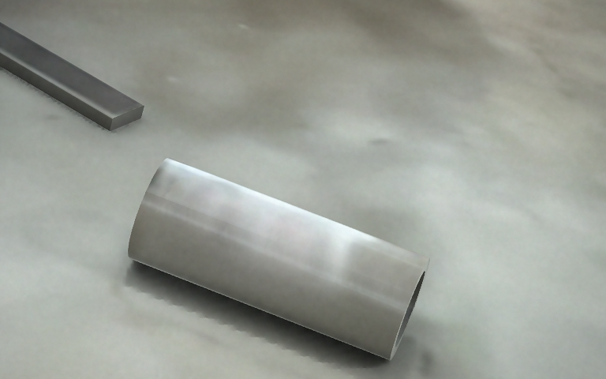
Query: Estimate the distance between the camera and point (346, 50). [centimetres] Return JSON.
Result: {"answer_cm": 87.5}
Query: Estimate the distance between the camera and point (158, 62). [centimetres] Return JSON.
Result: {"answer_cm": 82.7}
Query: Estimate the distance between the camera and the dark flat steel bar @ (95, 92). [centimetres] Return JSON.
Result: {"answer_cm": 78.5}
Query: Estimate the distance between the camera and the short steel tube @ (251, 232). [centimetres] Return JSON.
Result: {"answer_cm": 68.8}
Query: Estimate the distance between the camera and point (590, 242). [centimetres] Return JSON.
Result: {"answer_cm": 79.8}
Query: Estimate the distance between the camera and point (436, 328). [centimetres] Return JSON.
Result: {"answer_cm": 72.4}
